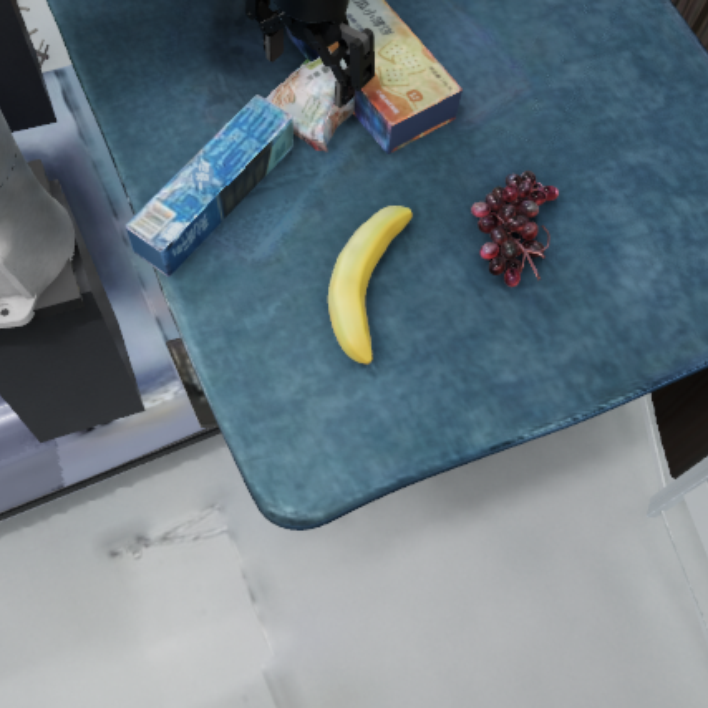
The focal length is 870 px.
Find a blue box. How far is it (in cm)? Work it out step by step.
Position in the image: (254, 128)
Opposite edges: (141, 257), (286, 111)
Size in the image = √((286 − 141)² + (257 − 111)²) = 206 px
True size ≈ 21.5 cm
Distance = focal length × true size / size in the image = 870 × 21.5 / 206 = 90.8 cm
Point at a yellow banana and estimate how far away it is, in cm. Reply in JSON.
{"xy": [357, 347], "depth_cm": 84.9}
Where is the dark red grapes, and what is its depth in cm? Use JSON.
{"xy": [518, 213], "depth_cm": 93.7}
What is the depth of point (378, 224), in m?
0.895
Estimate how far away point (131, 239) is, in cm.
86.3
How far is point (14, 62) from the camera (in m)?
1.211
